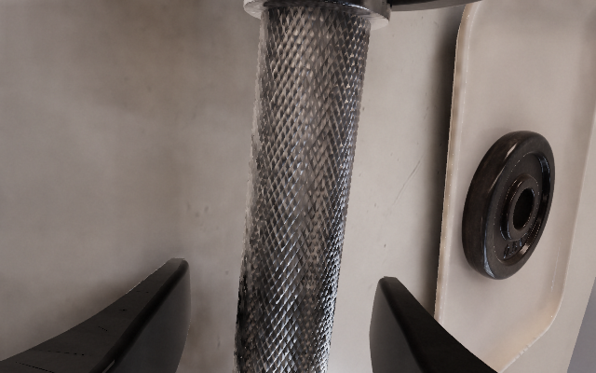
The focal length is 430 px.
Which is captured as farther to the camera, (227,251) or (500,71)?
(500,71)

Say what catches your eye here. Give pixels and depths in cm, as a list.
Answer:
- silver dumbbell bar [307,80]: 8.9 cm
- black plate [502,241]: 26.3 cm

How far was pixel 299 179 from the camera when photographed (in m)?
0.092

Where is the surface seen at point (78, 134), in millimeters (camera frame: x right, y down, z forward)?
(-59, -14, 115)

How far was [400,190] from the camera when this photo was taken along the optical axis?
21.1cm

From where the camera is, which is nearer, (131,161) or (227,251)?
(131,161)

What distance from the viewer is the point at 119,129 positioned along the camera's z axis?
0.121 metres

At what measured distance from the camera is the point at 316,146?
0.299 feet

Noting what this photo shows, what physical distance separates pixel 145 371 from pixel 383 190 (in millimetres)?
138

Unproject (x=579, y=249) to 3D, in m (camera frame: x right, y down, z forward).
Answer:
(0.274, 0.061, 0.417)

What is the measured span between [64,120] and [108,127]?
11mm

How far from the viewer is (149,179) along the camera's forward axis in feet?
0.425

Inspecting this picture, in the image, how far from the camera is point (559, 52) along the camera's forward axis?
11.15 inches

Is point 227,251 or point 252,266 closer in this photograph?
point 252,266

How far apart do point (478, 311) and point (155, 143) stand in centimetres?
25.1

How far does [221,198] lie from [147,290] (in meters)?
0.051

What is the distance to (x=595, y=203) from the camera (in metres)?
0.418

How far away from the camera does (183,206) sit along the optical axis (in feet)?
0.455
